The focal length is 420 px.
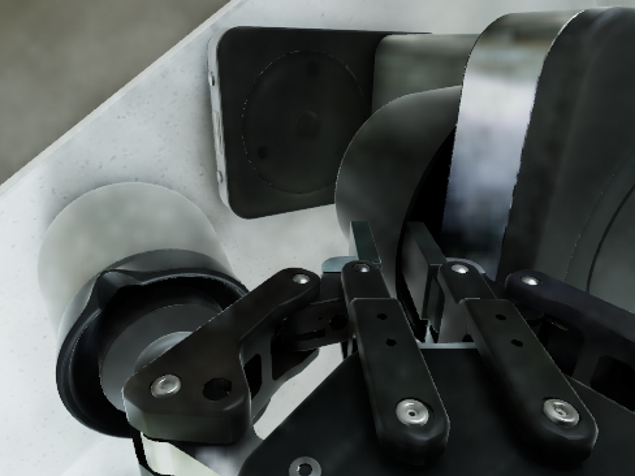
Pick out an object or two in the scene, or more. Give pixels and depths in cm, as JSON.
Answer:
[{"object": "coffee carafe", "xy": [145, 249], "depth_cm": 28.6}]

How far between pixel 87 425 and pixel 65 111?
36.0 cm

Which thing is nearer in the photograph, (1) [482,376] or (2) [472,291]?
(1) [482,376]

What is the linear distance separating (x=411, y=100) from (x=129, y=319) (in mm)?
204

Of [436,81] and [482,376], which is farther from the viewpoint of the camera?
[436,81]

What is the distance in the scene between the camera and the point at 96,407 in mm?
283

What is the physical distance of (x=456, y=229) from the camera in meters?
0.161

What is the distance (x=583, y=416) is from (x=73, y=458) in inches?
21.71

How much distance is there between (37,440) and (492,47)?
53.6 centimetres

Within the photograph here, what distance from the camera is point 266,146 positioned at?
15.92 inches

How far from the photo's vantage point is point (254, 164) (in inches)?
15.96

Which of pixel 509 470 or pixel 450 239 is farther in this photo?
pixel 450 239

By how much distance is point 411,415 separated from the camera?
7.1 centimetres

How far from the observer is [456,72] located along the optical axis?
0.341 meters

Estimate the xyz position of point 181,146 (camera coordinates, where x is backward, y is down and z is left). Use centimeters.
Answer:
(-40.4, -8.8, 12.9)

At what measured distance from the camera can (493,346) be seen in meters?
0.087

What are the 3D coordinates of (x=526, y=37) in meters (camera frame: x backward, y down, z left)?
(-0.127, -0.061, -0.063)

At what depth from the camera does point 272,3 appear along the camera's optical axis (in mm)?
397
